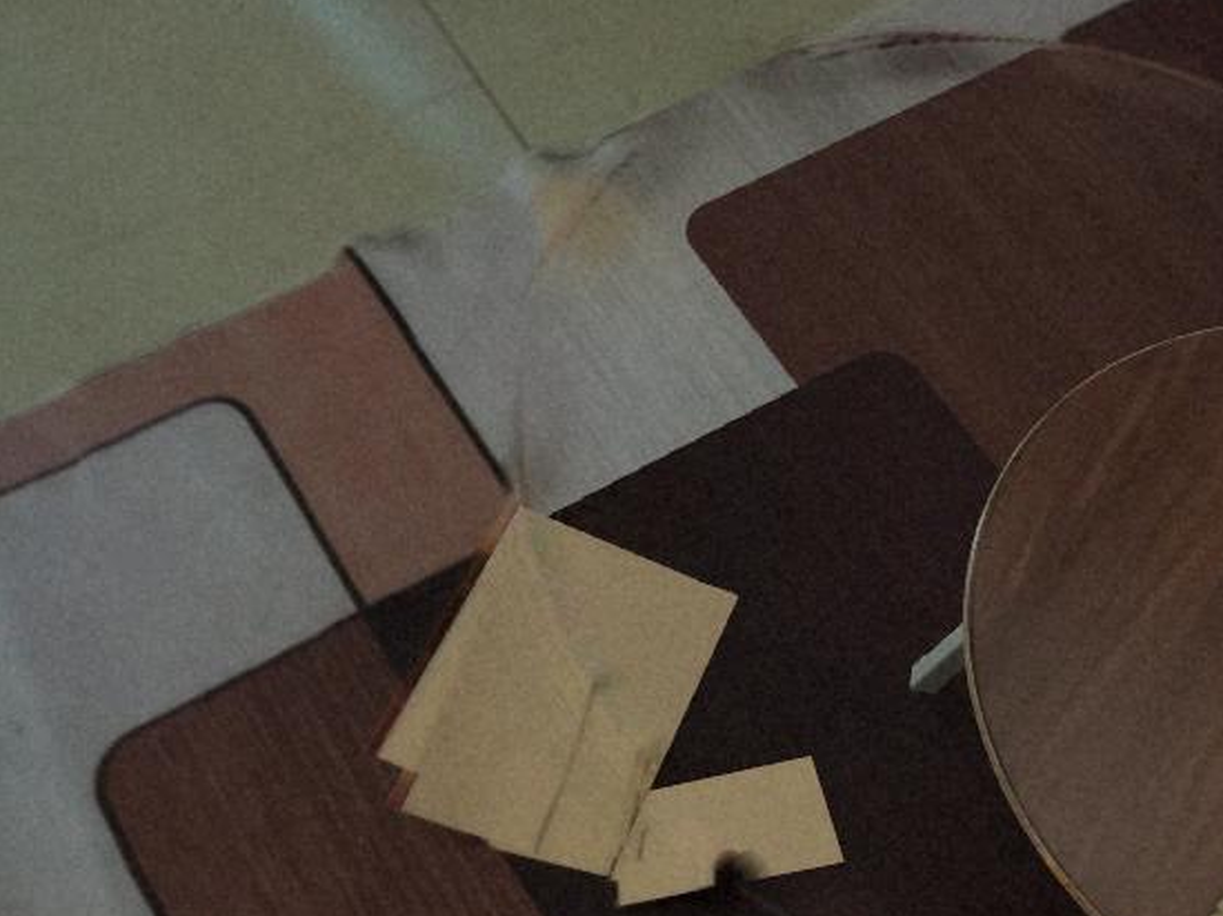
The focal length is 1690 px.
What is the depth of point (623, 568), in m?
1.644
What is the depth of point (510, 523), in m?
1.663
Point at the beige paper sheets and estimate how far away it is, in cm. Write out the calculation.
Position in the image: (597, 663)
Endpoints: (584, 871), (704, 582)
Apparent size = √((704 - 584)² + (871 - 582)²) = 313 px
Real size ≈ 30.7 cm
Depth = focal length × real size / apparent size = 1690 × 30.7 / 313 = 165.8 cm
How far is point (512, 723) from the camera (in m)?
1.564
